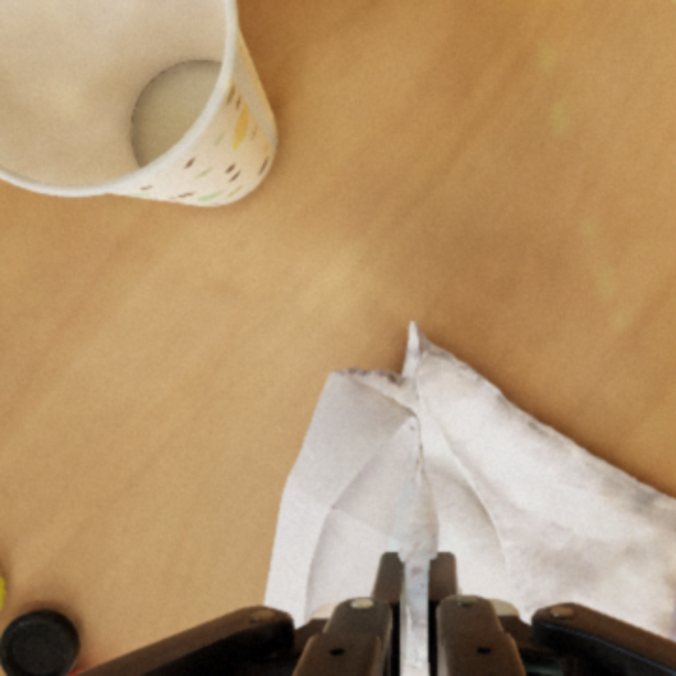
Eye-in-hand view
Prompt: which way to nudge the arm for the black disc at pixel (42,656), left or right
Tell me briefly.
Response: Should be left.

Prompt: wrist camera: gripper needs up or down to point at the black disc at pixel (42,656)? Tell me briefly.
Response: Down, in its own frame.

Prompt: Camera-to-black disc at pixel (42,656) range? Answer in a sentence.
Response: Its depth is about 11.7 inches.

